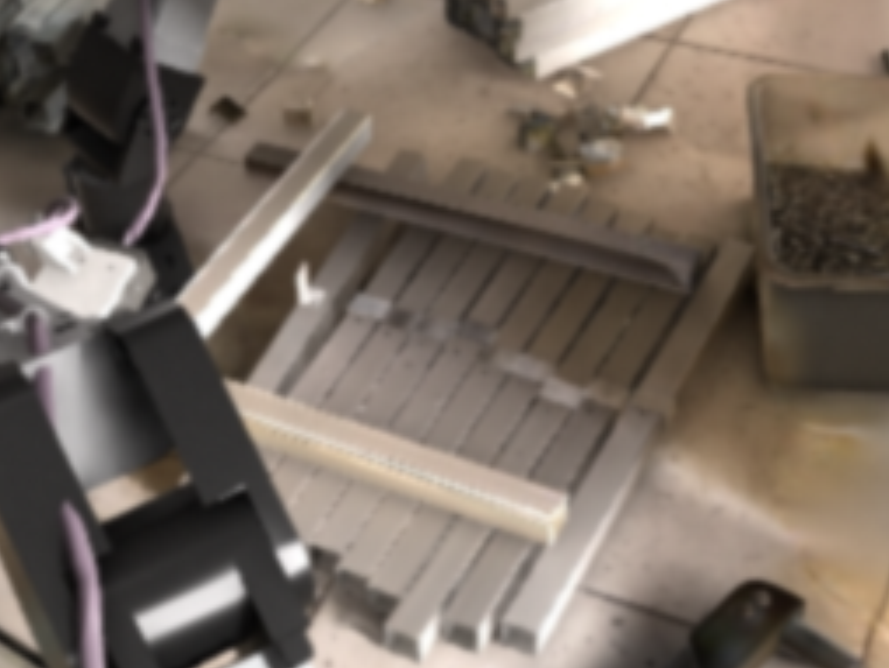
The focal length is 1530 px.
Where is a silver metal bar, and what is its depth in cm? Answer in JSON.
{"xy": [414, 624], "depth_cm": 86.2}
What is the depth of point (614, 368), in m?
1.007
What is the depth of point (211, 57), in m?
1.351
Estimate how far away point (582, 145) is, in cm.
121.6
